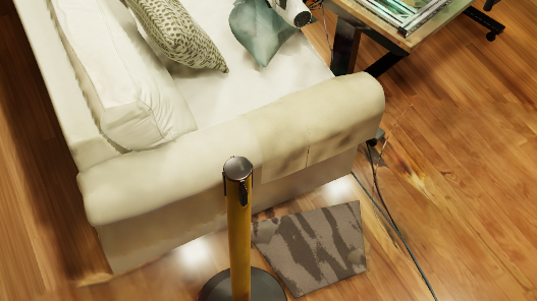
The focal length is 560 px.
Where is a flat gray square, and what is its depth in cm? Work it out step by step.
Position in the image: (314, 245)
Edge pixels: (267, 261), (363, 241)
Size in pixels = √((363 − 267)² + (261 − 241)²) = 98 px
Actual size ≈ 40.4 cm
Distance = focal length × actual size ÷ size in pixels = 560 × 40.4 ÷ 98 = 230.9 cm
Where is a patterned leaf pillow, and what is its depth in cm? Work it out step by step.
Position in the image: (184, 44)
Edge pixels: (145, 33), (181, 3)
Size in pixels = √((181 − 145)² + (33 − 3)²) = 47 px
Actual size ≈ 17.1 cm
Distance = focal length × actual size ÷ size in pixels = 560 × 17.1 ÷ 47 = 203.7 cm
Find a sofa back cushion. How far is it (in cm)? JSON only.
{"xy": [126, 79], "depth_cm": 165.0}
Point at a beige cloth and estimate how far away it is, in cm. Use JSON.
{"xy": [281, 120], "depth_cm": 186.5}
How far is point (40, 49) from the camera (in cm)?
181.5
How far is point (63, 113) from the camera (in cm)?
166.5
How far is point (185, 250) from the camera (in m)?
2.26
